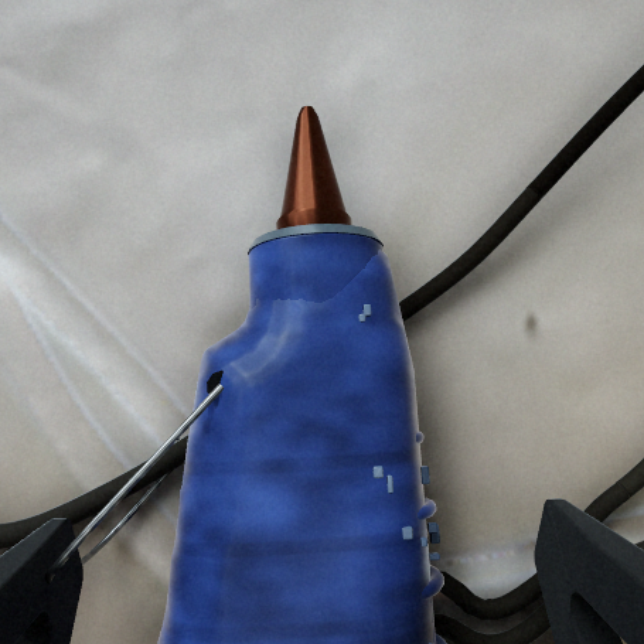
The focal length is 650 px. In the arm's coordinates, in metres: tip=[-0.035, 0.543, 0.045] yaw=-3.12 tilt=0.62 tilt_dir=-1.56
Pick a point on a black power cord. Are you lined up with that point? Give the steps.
Black power cord: pixel (411, 303)
Spot straight below the gripper: (306, 521)
Gap right in the image ≈ 0.022 m
Gap up in the image ≈ 0.043 m
Image right, in the arm's axes = (cos(yaw), sin(yaw)) = (cos(-3.12), sin(-3.12)) = (-1.000, -0.022)
Image up, in the arm's axes = (-sin(yaw), cos(yaw)) = (0.022, -1.000)
Move = gap right × image right + gap up × image up = 0.022 × (-1.000, -0.022) + 0.043 × (0.022, -1.000) = (-0.021, -0.043) m
Goal = tip + move = (-0.035, 0.543) + (-0.021, -0.043) = (-0.056, 0.500) m
Length of the move = √((-0.021)² + (-0.043)²) = 0.048 m
Lined up (within 0.02 m)? 0.048 ≥ 0.02, so no
